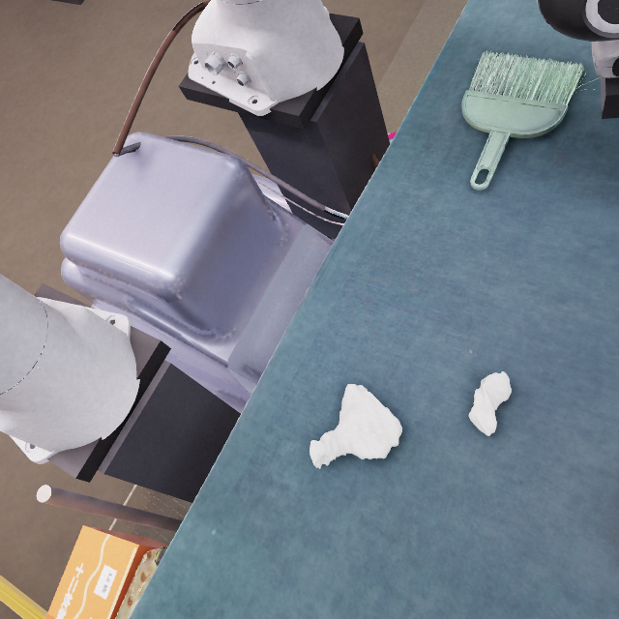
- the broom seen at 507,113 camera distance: 72.2 centimetres.
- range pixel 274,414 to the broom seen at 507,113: 43.4 centimetres.
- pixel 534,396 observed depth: 59.0 centimetres.
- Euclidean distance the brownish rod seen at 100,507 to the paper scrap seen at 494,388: 64.6 centimetres.
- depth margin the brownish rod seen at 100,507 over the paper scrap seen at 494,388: 36.3 centimetres.
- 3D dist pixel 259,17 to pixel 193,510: 54.6 centimetres.
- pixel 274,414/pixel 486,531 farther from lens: Pixel 274,414.
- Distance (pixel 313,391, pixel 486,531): 21.4 centimetres.
